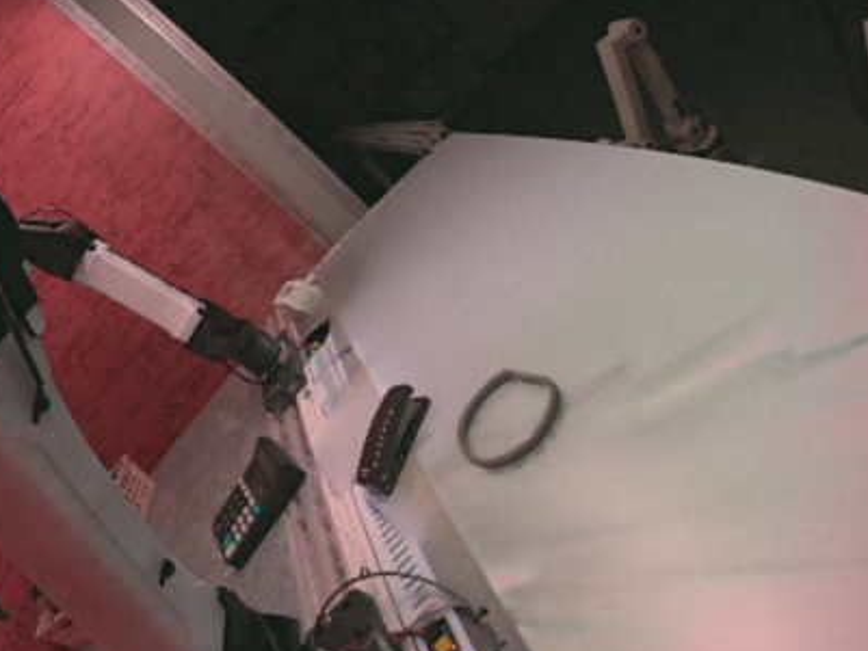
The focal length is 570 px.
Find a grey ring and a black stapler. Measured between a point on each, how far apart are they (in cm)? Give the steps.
Grey ring: at (492, 386), depth ≈ 48.8 cm
Black stapler: at (382, 437), depth ≈ 50.5 cm
Difference across the image ≈ 10.7 cm
Depth difference = 50.5 - 48.8 = 1.7 cm
Distance = sqrt(difference across the image^2 + depth difference^2) = sqrt(10.7^2 + 1.7^2) = 10.8 cm
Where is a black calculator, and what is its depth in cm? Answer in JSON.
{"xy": [275, 489], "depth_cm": 61.5}
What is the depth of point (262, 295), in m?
1.11
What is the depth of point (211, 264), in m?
1.04
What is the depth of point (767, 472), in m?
0.29
